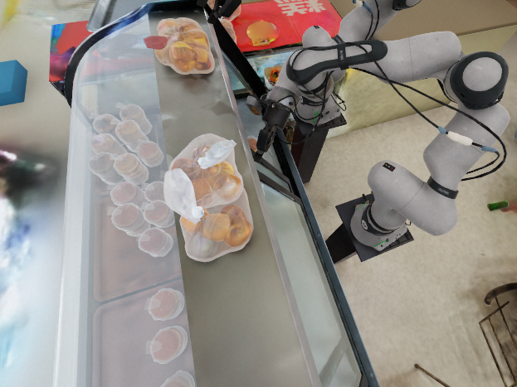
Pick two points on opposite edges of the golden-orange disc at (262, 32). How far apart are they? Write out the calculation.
Real size ≈ 15.9 cm
Opposite edges: (247, 35), (278, 30)
Size in pixels = √((278 − 247)² + (35 − 30)²) = 31 px
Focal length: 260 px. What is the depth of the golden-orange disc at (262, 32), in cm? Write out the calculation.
Distance from the camera = focal length × real size ÷ size in pixels = 260 × 15.9 ÷ 31 = 133.4 cm
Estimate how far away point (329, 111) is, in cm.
123.4
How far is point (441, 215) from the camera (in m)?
0.659
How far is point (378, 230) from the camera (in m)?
0.872
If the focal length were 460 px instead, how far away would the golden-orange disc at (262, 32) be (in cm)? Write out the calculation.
Distance from the camera = focal length × real size ÷ size in pixels = 460 × 15.9 ÷ 31 = 235.9 cm
